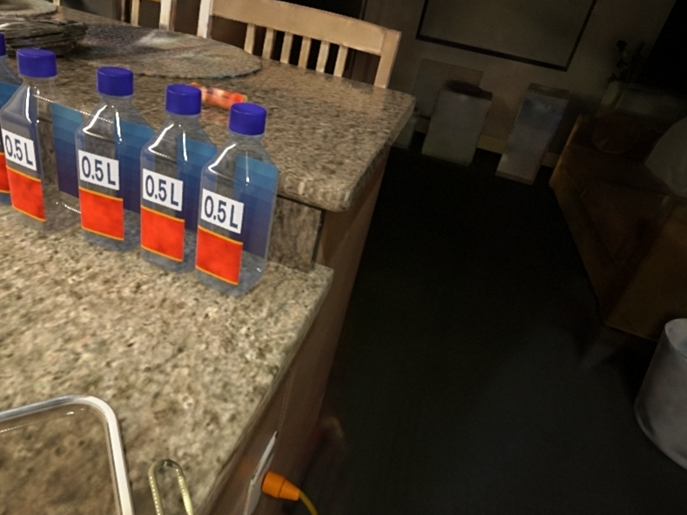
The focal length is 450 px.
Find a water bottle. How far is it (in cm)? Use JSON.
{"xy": [220, 253], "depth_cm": 41.6}
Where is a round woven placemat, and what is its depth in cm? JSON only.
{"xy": [116, 50], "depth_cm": 72.4}
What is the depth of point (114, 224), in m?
0.45
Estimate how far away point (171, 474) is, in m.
0.28
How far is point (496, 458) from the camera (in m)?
1.32
